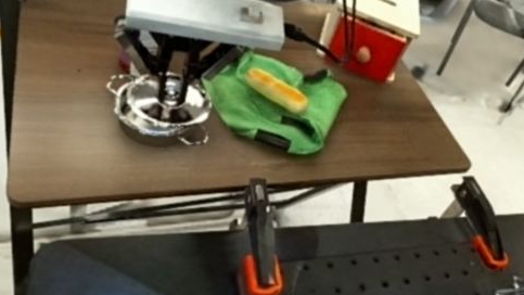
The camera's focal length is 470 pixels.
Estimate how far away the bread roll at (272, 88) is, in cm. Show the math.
Physical size ~ 10.1 cm
Edges: (246, 73), (305, 107)
Size in pixels = sqrt((305 - 246)**2 + (107 - 73)**2) = 68 px
Depth = focal length * physical size / size in pixels = 470 * 10.1 / 68 = 69.8 cm
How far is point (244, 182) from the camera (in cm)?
57.5
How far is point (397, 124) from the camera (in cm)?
76.9
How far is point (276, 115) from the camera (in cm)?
67.2
